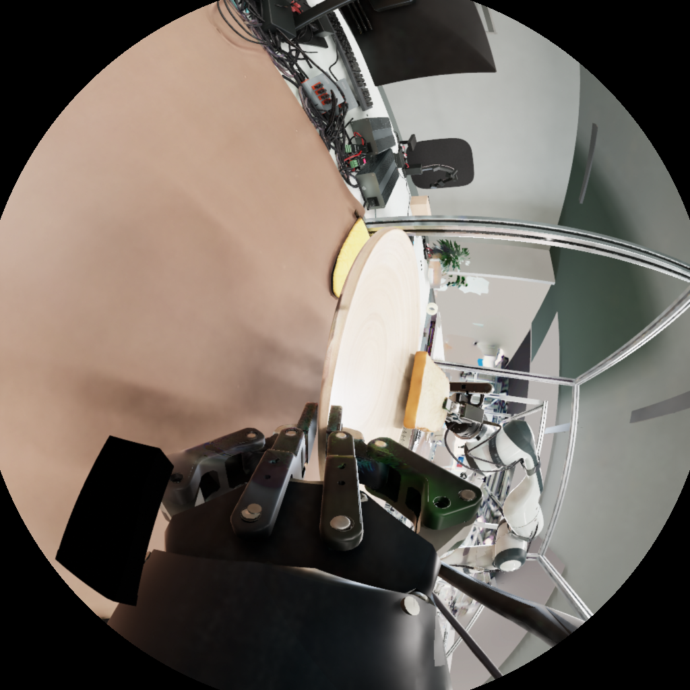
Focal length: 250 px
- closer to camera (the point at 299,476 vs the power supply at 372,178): the point at 299,476
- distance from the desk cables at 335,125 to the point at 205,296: 20.3 in
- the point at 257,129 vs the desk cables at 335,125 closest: the point at 257,129
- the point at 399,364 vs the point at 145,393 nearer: the point at 145,393
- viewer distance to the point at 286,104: 12.2 in
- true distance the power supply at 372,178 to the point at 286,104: 13.1 in
